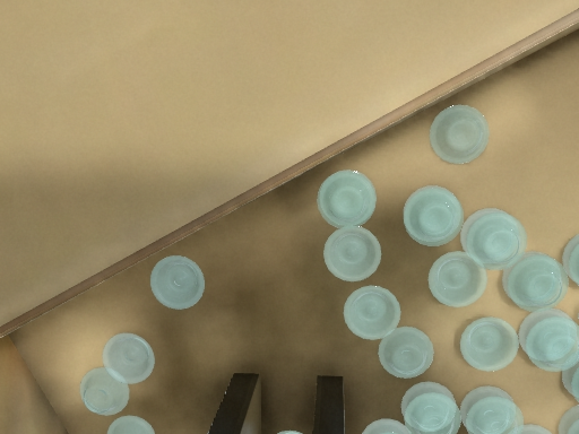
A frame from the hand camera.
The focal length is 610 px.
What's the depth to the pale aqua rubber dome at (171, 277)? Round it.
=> roughly 0.15 m
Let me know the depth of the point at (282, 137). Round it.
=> roughly 0.11 m
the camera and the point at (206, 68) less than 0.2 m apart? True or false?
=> true
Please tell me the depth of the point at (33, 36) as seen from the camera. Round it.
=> roughly 0.11 m
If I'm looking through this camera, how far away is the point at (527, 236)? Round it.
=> roughly 0.15 m
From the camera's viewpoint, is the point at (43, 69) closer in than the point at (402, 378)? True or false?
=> true
